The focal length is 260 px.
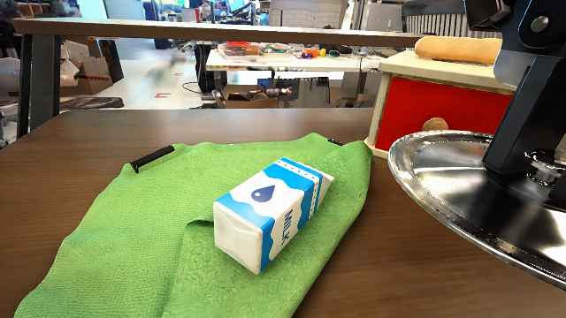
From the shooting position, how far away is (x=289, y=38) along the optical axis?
0.36 m

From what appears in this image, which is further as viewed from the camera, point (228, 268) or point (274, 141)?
point (274, 141)

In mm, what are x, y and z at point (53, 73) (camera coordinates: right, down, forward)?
(-345, -128, 389)

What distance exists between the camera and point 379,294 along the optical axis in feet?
0.53

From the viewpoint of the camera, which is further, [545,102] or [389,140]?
[389,140]

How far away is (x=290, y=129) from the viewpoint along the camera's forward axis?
0.38m

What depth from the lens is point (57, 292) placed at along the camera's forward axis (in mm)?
145

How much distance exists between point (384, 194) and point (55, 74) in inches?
19.37

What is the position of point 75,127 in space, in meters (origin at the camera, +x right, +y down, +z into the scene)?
(-0.282, -0.043, 0.352)

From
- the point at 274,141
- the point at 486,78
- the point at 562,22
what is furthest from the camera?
the point at 274,141

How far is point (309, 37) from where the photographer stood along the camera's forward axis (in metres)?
0.37

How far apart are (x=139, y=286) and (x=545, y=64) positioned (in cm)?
20.7

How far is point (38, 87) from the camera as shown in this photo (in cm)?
38.3

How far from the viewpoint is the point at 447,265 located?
0.18 m

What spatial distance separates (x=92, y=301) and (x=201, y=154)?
0.585 feet

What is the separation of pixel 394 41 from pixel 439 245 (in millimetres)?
315

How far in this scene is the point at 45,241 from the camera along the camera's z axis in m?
0.18

